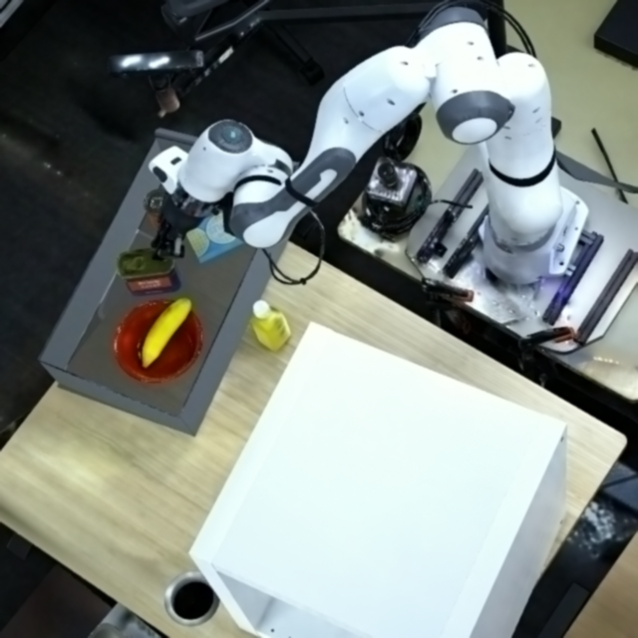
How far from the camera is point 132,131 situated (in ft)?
14.197

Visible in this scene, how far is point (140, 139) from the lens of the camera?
4313mm

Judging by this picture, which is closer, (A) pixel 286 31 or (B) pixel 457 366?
(B) pixel 457 366

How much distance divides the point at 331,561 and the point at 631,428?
169.1 cm

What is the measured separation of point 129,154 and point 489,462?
7.325 feet

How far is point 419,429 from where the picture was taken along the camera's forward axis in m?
2.327

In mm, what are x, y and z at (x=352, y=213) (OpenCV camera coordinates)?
(66, -208, 3224)

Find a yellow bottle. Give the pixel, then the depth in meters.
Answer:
(276, 327), 2.804 meters

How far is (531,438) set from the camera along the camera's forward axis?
7.537 ft

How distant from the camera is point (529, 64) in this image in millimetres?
2523

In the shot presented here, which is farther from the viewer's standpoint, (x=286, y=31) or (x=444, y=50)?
(x=286, y=31)

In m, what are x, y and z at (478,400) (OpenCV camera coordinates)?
(0.229, 0.116, 2.332)

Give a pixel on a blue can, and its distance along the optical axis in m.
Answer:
(134, 262), 2.885 m

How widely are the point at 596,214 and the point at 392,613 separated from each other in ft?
3.862

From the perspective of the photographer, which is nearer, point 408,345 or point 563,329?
point 408,345

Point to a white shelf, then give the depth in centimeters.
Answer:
[459,538], 225.1 centimeters

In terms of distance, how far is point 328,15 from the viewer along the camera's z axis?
304.7 cm

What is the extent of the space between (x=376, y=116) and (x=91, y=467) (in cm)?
81.6

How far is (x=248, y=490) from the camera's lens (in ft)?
7.620

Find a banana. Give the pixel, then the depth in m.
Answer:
(176, 314), 2.836 m

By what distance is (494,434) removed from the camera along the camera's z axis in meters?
2.308
